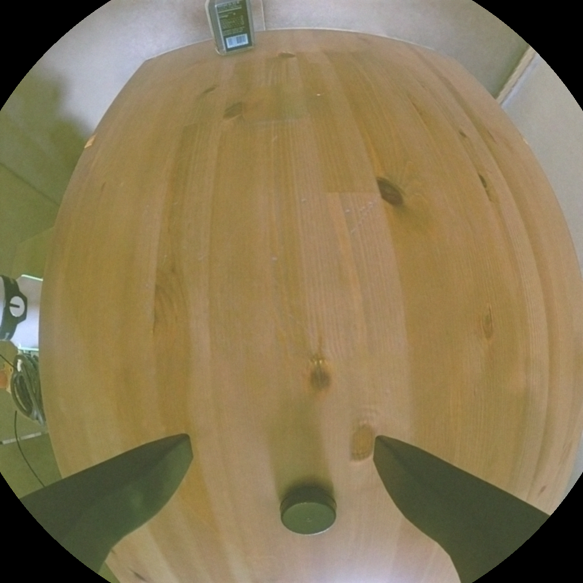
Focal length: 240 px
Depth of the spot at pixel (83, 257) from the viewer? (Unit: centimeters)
17.0 centimeters
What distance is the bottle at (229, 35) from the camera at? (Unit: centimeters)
20.1 centimeters
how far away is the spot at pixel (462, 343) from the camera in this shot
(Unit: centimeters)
14.9 centimeters
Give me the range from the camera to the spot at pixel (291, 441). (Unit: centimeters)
13.9 centimeters
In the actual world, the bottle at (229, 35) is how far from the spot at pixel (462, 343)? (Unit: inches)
19.7 inches
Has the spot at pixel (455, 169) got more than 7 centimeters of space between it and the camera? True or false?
True
